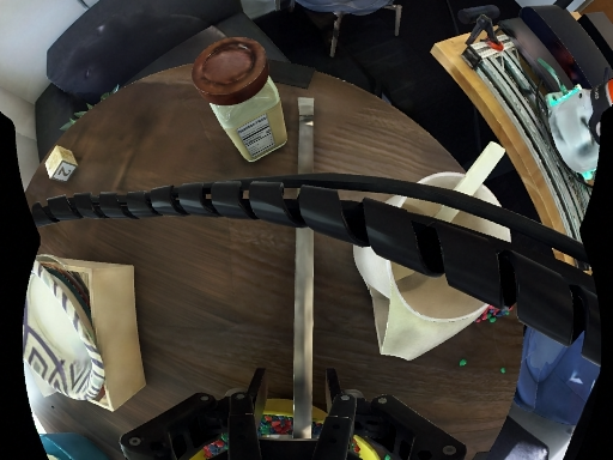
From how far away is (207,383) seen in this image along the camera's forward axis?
0.21 m

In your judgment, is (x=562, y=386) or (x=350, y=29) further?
(x=350, y=29)

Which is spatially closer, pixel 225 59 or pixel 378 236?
pixel 378 236

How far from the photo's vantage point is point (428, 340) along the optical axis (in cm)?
13.1

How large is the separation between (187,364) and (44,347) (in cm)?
17.1

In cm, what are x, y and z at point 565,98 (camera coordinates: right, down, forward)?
(45.9, -23.2, 26.5)

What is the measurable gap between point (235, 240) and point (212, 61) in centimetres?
14.5

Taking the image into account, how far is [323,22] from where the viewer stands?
133.8 cm

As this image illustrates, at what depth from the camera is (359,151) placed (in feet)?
0.75

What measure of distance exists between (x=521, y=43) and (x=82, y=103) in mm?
1557

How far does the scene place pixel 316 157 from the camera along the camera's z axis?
22.8 centimetres

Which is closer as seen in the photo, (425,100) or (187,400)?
(187,400)

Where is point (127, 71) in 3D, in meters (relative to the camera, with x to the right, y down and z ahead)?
(-0.831, -0.737, 0.877)

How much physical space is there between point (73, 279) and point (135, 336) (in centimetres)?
8.5

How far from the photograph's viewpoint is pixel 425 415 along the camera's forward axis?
0.21 m

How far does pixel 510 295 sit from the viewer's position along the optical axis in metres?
0.04

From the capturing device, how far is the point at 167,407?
0.21 meters
